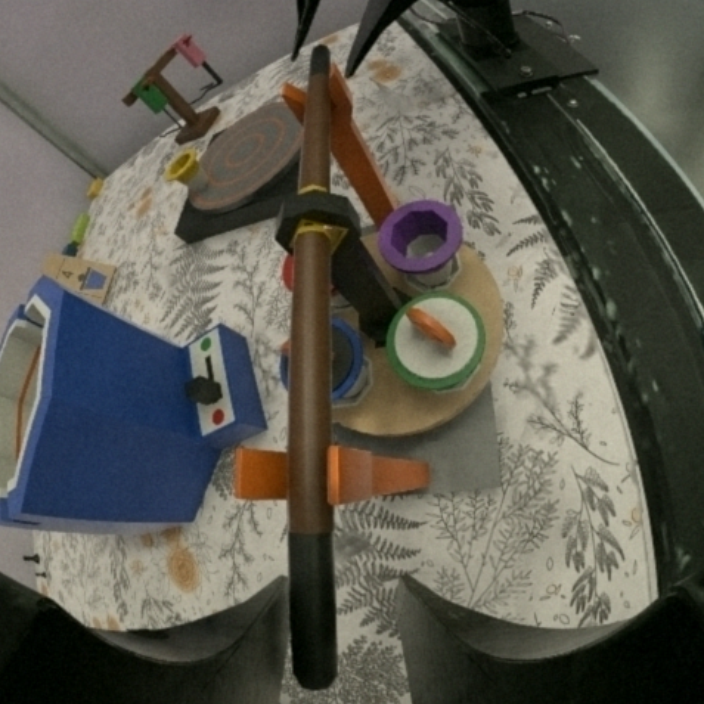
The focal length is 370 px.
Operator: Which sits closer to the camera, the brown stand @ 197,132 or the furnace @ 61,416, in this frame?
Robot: the furnace
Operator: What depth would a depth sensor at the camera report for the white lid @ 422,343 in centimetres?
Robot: 16 centimetres
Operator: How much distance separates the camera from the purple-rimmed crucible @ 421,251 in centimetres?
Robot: 21 centimetres
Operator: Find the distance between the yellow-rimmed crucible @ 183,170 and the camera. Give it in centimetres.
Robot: 32 centimetres
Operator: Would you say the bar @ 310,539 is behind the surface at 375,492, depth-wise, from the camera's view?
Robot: no
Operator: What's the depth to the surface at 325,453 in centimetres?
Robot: 10 centimetres
